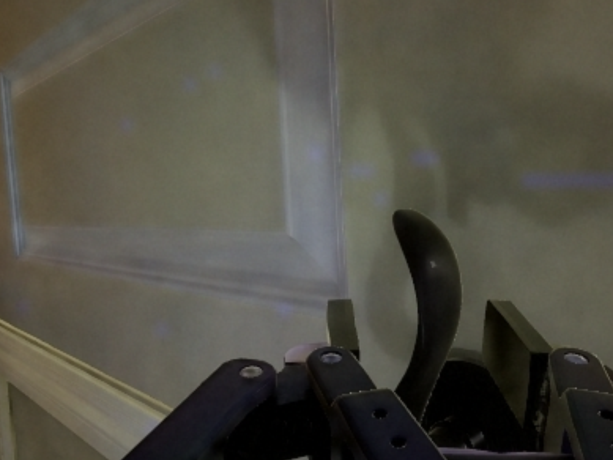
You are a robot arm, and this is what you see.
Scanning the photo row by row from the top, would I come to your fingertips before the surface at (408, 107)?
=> No.
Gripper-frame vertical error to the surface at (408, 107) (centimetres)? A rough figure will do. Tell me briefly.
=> 7 cm up.
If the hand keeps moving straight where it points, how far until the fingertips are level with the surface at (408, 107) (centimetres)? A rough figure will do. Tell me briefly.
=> Roughly 9 cm.
